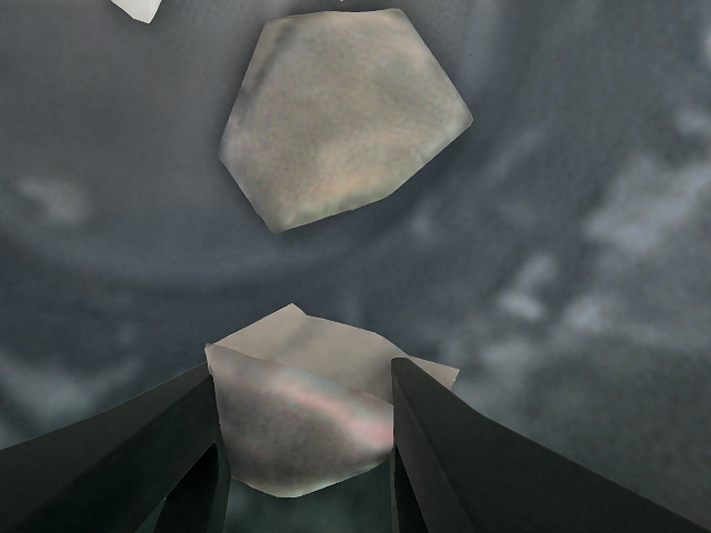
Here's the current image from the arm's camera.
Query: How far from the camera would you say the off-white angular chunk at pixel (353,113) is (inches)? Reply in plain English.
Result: The camera is separated from the off-white angular chunk at pixel (353,113) by 5.0 in.
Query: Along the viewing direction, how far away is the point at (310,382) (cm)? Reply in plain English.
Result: The point at (310,382) has a depth from the camera of 9.0 cm.
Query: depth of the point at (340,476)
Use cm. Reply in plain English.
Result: In this image, the depth of the point at (340,476) is roughly 10.1 cm.
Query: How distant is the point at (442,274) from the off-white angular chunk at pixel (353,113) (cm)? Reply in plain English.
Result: The off-white angular chunk at pixel (353,113) and the point at (442,274) sit about 4.3 cm from each other.
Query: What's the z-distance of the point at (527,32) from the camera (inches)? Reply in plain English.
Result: In camera coordinates, the point at (527,32) has a depth of 5.4 in.
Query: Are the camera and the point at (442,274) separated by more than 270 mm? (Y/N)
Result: N.
